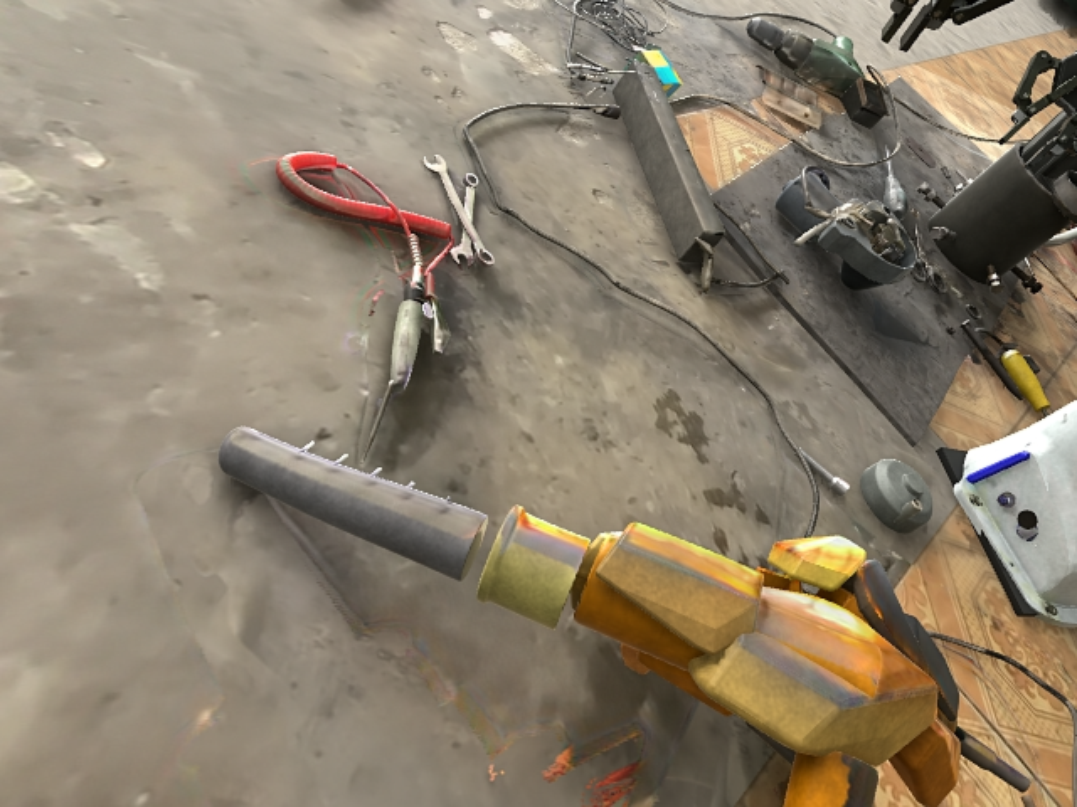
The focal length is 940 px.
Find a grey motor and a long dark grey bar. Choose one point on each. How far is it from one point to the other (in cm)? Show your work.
Grey motor: at (845, 241), depth ≈ 109.4 cm
Long dark grey bar: at (680, 174), depth ≈ 105.8 cm
Offset in the image plane ≈ 20.9 cm
Depth offset = 109.4 − 105.8 = 3.6 cm
Straight-line distance = √(offset in the image plane² + depth offset²) = √(20.9² + 3.6²) = 21.2 cm
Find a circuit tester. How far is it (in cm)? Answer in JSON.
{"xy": [403, 365], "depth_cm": 73.1}
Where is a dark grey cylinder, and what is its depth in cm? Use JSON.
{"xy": [992, 236], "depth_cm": 135.0}
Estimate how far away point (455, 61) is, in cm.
106.2
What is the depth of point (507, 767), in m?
0.597
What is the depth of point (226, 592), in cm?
57.8
